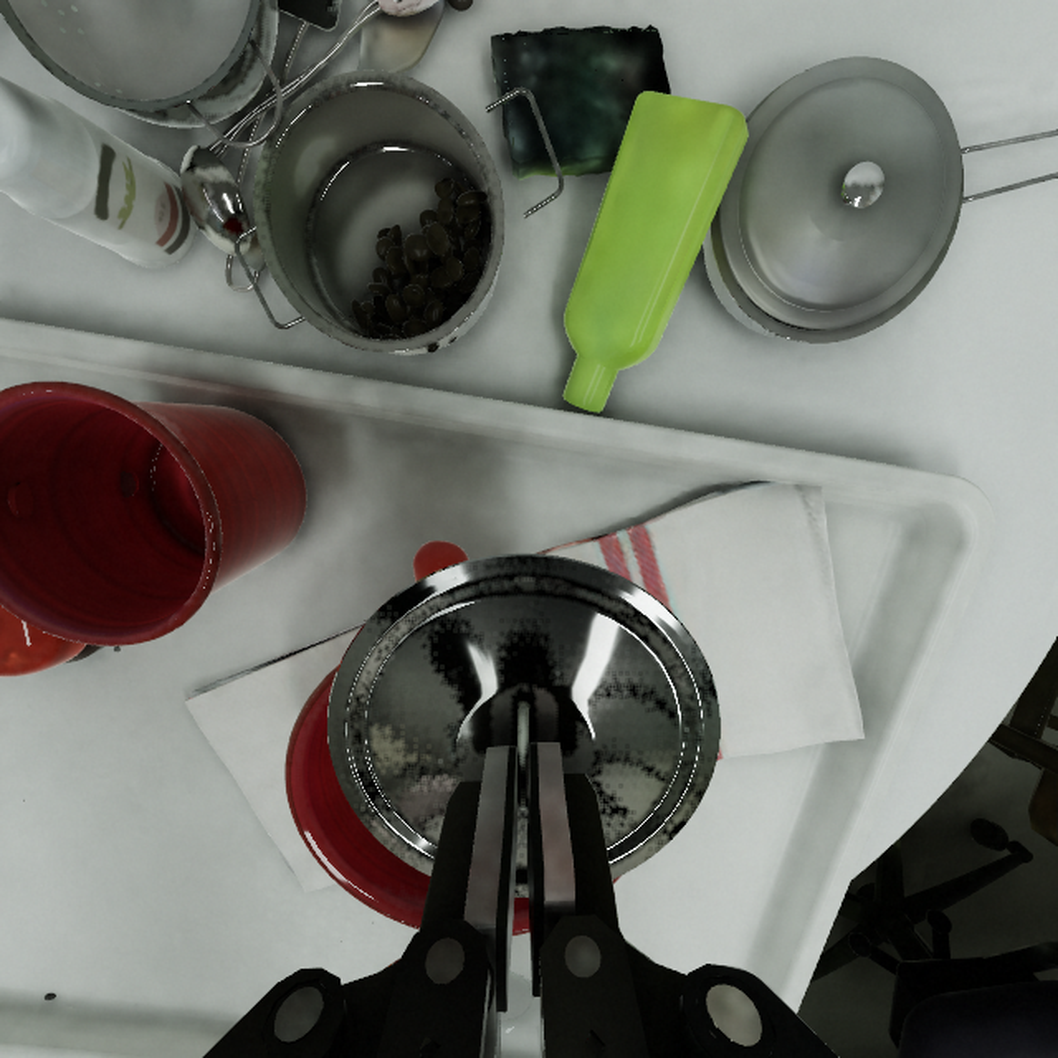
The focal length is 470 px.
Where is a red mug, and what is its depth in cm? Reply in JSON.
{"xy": [85, 536], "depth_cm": 19.6}
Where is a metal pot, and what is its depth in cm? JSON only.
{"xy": [377, 142], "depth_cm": 20.1}
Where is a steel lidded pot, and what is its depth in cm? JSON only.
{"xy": [714, 245], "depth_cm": 19.0}
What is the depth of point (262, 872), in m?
0.289
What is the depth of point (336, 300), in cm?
21.8
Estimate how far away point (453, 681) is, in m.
0.111
